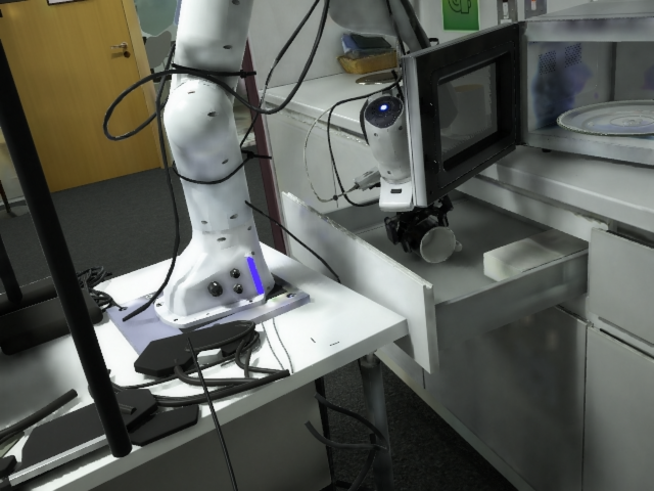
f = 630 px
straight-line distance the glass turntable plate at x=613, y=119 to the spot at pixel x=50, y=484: 113.1 cm
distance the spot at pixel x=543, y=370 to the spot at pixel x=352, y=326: 49.1 cm
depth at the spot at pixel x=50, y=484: 78.0 cm
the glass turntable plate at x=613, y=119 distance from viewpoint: 122.2 cm
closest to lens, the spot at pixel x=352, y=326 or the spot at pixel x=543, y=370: the spot at pixel x=352, y=326
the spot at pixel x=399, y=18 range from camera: 108.5 cm
